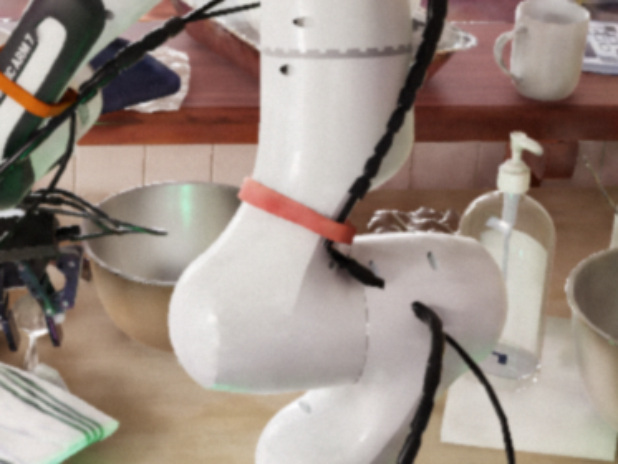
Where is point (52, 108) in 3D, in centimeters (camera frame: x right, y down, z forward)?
(-21.0, -10.1, 164.1)

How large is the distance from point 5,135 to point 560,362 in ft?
2.243

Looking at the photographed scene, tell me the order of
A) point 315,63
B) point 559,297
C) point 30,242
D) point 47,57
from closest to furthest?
point 315,63
point 47,57
point 30,242
point 559,297

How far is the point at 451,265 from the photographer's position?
1.459m

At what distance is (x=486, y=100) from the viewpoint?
7.433 ft

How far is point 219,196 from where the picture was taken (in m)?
2.108

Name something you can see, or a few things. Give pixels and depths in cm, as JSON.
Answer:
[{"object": "white mug", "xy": [554, 50], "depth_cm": 223.5}]

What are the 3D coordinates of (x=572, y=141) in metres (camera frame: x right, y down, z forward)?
(0.301, -0.103, 2.296)

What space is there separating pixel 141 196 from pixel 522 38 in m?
0.475

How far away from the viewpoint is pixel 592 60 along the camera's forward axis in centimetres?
238.7

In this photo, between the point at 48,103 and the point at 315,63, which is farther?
the point at 48,103

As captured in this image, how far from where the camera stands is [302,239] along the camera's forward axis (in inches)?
55.38

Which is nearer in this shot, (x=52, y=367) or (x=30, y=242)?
(x=30, y=242)

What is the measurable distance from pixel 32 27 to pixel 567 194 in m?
0.988

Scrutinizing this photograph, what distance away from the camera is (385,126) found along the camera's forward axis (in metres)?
1.412

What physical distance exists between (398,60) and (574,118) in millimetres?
883

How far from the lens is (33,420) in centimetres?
181.0

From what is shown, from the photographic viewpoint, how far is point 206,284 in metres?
1.414
